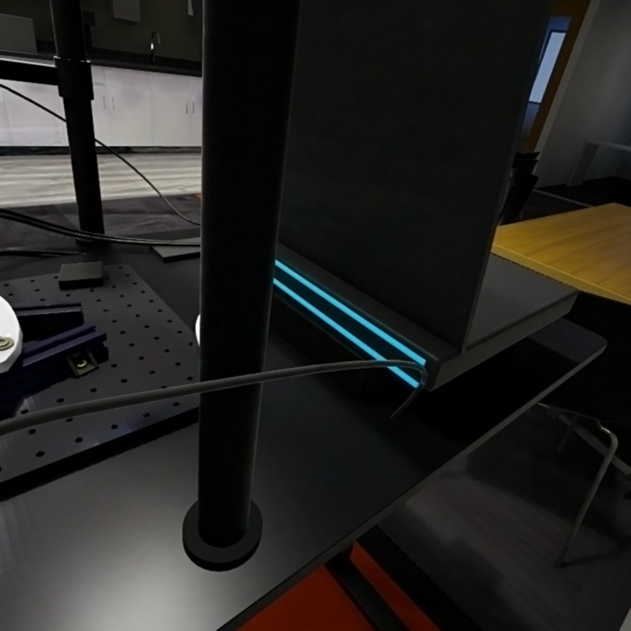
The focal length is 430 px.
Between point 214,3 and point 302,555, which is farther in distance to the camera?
point 302,555

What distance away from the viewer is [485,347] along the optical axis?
392mm

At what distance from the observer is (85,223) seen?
2.088ft

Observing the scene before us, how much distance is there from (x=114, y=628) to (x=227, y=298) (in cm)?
19.8

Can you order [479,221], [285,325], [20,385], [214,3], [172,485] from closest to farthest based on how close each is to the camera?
[214,3], [479,221], [172,485], [20,385], [285,325]

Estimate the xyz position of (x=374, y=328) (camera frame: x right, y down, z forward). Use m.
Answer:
(0.052, 0.011, 0.381)

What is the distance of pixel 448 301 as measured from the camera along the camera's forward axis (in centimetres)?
34.5

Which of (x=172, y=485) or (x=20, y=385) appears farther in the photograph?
(x=20, y=385)

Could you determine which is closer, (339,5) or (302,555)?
(302,555)

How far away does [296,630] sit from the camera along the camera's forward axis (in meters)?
1.035

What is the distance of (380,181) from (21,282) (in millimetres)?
434

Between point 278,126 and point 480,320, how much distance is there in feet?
1.029

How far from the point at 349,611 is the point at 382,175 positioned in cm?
113.5

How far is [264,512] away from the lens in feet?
1.013

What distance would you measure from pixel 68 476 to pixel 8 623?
0.312 ft

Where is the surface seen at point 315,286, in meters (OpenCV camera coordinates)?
(0.000, -0.029, 0.433)

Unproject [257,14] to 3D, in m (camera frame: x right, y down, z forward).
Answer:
(-0.018, -0.094, 0.135)

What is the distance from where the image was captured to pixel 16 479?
293mm

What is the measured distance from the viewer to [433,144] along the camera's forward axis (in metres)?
0.296

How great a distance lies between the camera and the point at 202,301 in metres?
0.194

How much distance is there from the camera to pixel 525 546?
131.6 cm

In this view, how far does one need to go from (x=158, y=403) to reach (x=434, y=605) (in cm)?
111.5

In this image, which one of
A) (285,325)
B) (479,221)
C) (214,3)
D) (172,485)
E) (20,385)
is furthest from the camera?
(285,325)
